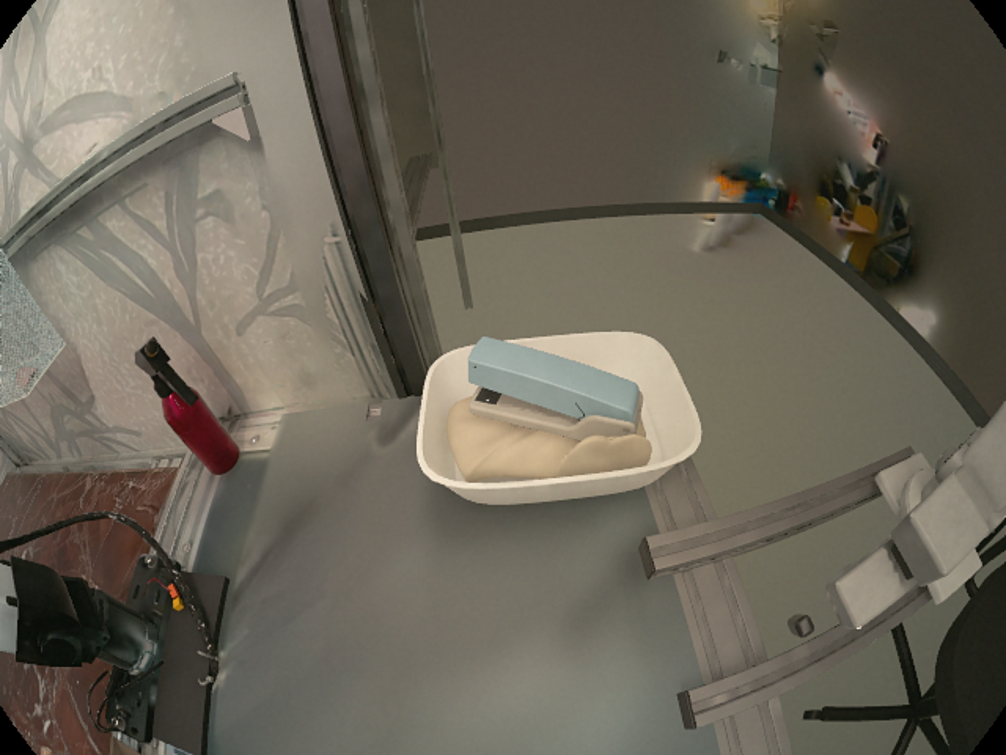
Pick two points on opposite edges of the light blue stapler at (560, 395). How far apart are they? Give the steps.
True span ≈ 14.1 cm
Edges: (468, 372), (639, 415)
Span in the image = √((639 − 468)² + (415 − 372)²) = 176 px
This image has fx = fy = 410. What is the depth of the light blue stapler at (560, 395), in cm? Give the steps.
Depth = focal length × true span / span in the image = 410 × 14.1 / 176 = 32.8 cm
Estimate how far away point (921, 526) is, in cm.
9.5
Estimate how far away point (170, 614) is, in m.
0.264
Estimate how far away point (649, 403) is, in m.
0.403
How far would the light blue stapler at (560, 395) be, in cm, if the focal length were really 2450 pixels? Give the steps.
Depth = focal length × true span / span in the image = 2450 × 14.1 / 176 = 196.3 cm
